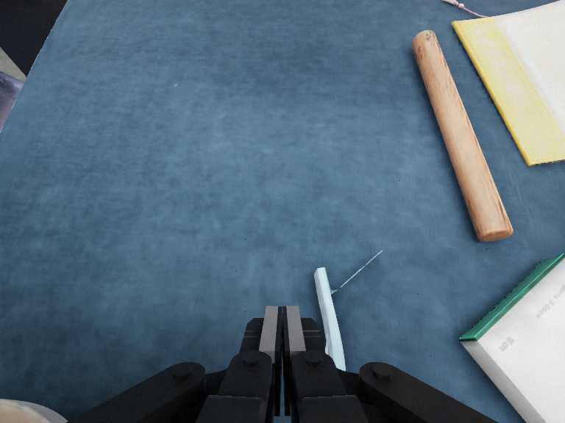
> How much does the wrist need to advance for the fingertips to be even with the brown wooden stick at (470, 153)?
A. 5.5 cm
B. 9.6 cm
C. 3.2 cm
D. 16.7 cm
D.
> pixel (493, 66) relative to the jaws, all three axes please
A. left 24.1 cm, up 18.8 cm, forward 25.5 cm
B. right 24.1 cm, up 18.8 cm, forward 25.5 cm
C. right 24.1 cm, down 18.8 cm, forward 25.5 cm
D. left 24.1 cm, down 18.8 cm, forward 25.5 cm
B.
> What is the separation between the fingertips and the light blue strip at (333, 351)?
A. 19.8 cm
B. 10.7 cm
B.
> Find which of pixel (435, 48) and pixel (4, 408) is closer to the robot's fingertips.
A. pixel (4, 408)
B. pixel (435, 48)
A.
> Side of the brown wooden stick at (470, 153) with respect to the end effector: left or right?
A. left
B. right
B.
